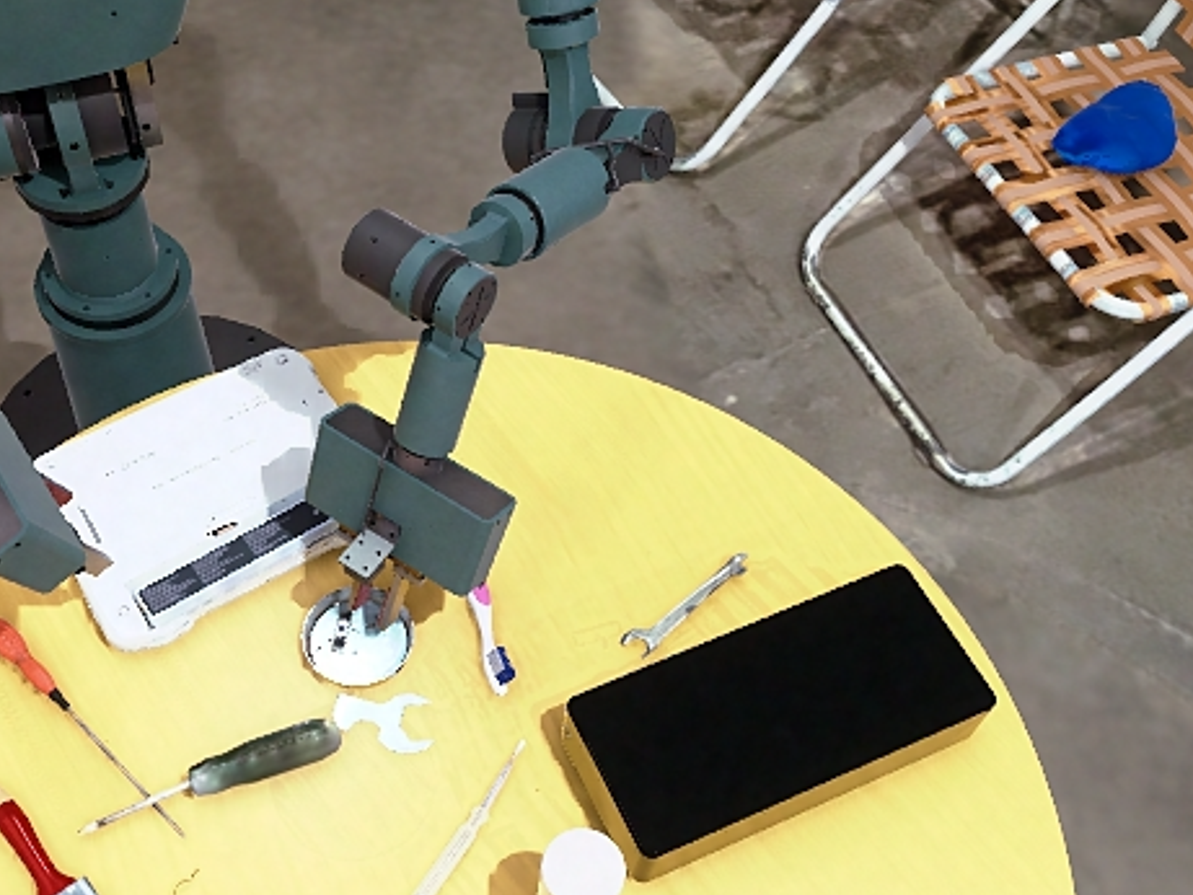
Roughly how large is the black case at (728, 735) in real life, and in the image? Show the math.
Real size: about 30.7 cm
Endpoints: (590, 798), (954, 634)
Size in pixels = sqrt((954 - 590)^2 + (798 - 634)^2) = 399 px
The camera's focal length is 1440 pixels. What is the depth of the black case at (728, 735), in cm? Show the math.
Depth = focal length * real size / size in pixels = 1440 * 30.7 / 399 = 110.8 cm
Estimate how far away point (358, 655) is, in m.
1.150
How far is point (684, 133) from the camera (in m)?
2.544
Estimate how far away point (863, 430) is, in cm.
219.9
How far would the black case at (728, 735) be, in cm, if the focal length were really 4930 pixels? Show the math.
Depth = focal length * real size / size in pixels = 4930 * 30.7 / 399 = 379.3 cm
